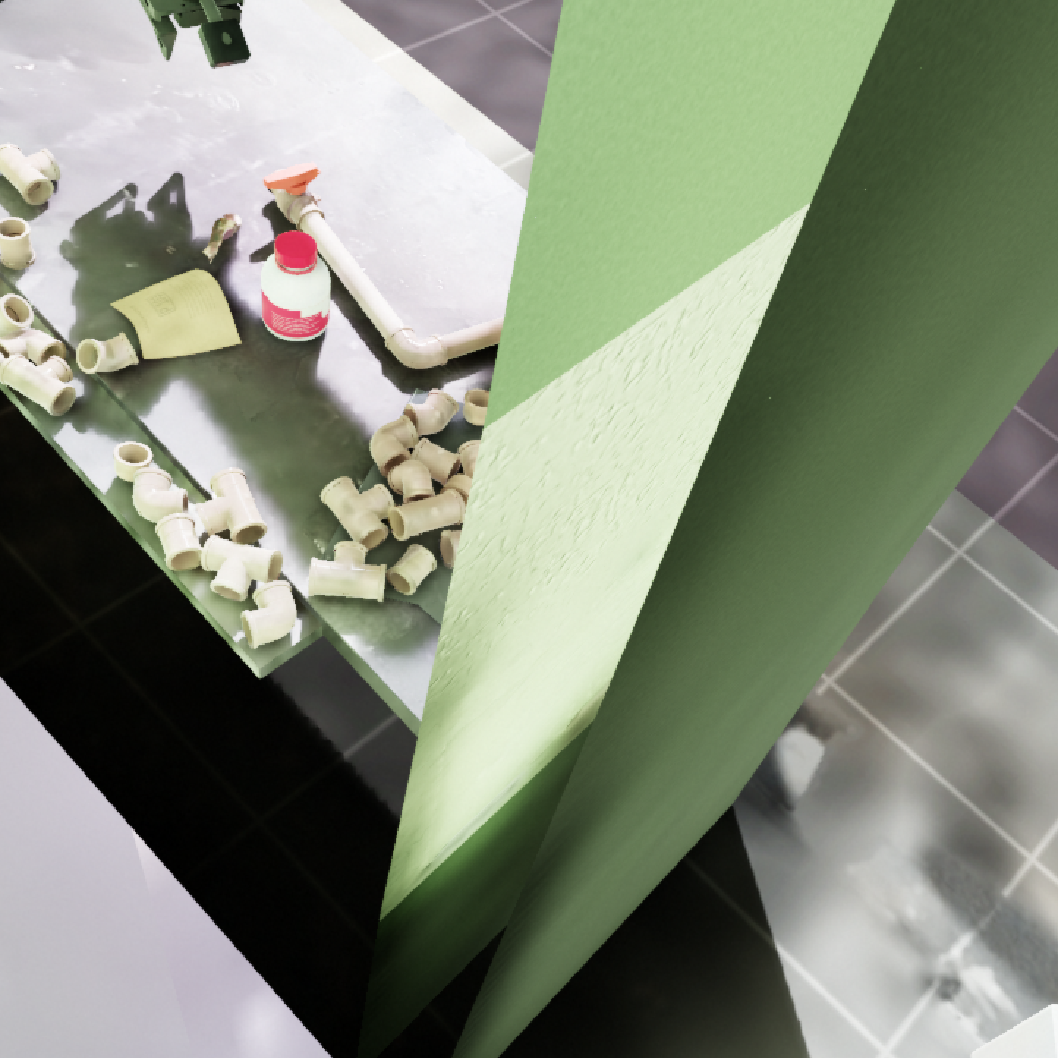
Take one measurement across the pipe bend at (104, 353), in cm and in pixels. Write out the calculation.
Physical span ≈ 5.6 cm
Edges: (76, 359), (133, 349)
Span in pixels = √((133 − 76)² + (359 − 349)²) = 58 px
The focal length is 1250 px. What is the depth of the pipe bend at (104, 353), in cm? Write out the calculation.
Depth = focal length × physical span / span in pixels = 1250 × 5.6 / 58 = 120.7 cm
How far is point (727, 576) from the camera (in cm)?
59.7
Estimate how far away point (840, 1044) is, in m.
1.789
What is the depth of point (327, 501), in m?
1.228
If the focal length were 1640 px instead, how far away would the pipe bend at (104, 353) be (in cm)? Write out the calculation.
Depth = focal length × physical span / span in pixels = 1640 × 5.6 / 58 = 158.3 cm
